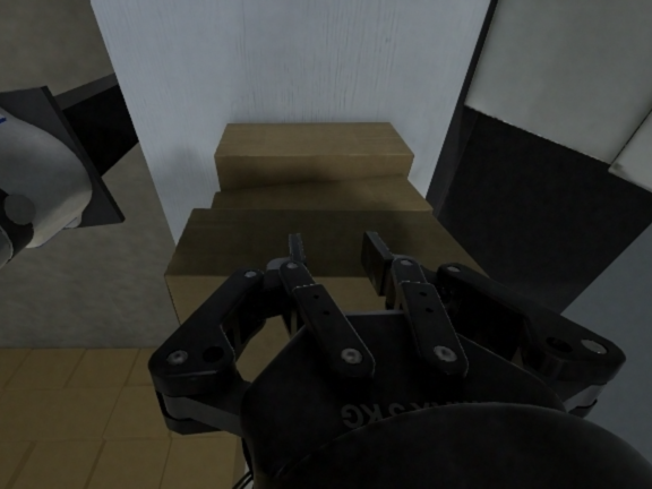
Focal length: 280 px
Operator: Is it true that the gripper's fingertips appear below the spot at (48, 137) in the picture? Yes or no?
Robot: Yes
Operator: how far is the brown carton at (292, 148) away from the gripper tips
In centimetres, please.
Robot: 18.4 centimetres
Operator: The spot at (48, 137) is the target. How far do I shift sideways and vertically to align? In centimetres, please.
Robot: 33.0 centimetres to the left; 4.3 centimetres up
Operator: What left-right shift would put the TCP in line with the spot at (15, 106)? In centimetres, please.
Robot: 35.6 centimetres to the left
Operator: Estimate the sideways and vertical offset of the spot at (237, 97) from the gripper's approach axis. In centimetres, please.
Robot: 8.4 centimetres to the left; 8.9 centimetres up
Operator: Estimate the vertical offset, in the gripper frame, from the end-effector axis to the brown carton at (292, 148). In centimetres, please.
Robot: 3.6 centimetres up
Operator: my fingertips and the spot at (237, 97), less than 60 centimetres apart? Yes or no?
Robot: Yes
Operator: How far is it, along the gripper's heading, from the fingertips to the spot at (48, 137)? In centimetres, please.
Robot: 24.6 centimetres
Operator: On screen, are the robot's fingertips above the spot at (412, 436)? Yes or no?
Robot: Yes
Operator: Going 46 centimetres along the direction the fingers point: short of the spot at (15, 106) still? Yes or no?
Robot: No
